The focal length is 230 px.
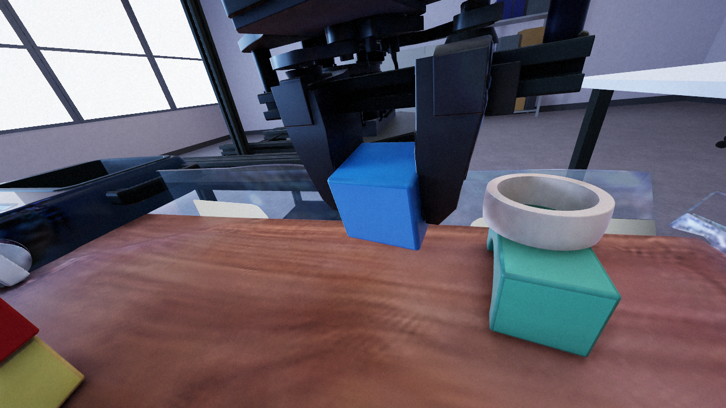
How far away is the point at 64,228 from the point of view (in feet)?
0.604

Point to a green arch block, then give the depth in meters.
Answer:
[532, 302], 0.078 meters

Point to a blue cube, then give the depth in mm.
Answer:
(374, 196), 74 mm

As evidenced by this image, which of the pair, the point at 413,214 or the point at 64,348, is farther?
the point at 64,348

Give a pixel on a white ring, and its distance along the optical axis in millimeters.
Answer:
[579, 229], 78 millimeters

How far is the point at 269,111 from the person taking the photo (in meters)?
0.094

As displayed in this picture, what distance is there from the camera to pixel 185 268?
0.151 meters

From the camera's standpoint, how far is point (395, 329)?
0.320ft

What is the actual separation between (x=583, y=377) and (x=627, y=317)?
0.123 ft

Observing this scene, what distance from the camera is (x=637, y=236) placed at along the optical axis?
13.0 centimetres

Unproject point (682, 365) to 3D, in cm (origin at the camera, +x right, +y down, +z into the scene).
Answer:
(10.4, 5.3, 7.5)

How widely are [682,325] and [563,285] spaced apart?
0.062 meters

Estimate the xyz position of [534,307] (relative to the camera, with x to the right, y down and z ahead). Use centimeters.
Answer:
(5.8, 3.5, 7.8)

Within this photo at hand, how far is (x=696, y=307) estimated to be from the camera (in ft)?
0.299

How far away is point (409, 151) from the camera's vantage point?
0.081m

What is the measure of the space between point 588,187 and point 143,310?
21.9 centimetres

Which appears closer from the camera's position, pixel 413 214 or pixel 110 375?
pixel 413 214

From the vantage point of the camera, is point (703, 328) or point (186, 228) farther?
point (186, 228)

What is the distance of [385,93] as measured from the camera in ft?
0.234

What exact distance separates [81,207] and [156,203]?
0.185ft
